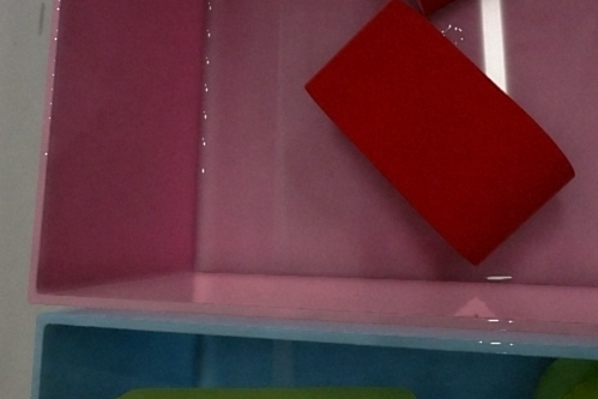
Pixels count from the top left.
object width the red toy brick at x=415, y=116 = 32 mm
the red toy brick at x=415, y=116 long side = 60 mm
